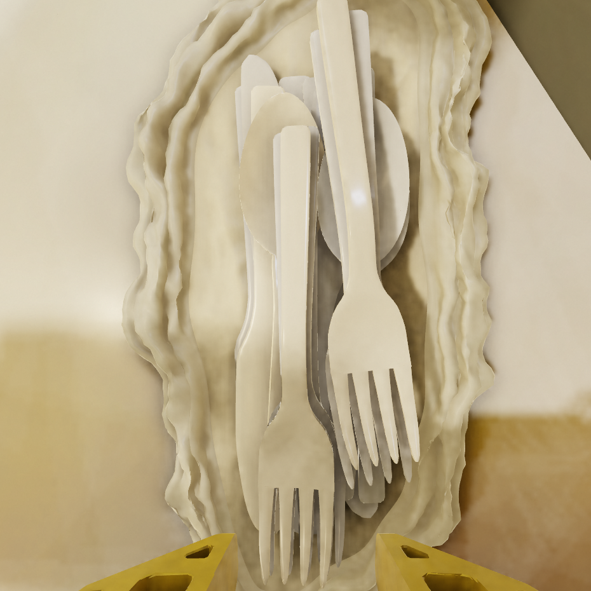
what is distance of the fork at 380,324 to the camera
4.1 in

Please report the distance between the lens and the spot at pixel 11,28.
5.8 in

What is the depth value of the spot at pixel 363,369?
4.1 in

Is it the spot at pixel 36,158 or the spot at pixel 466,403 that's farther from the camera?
the spot at pixel 36,158

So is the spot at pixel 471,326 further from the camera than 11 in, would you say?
no

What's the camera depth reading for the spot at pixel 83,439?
5.7 in

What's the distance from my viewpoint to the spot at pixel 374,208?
4.2 in

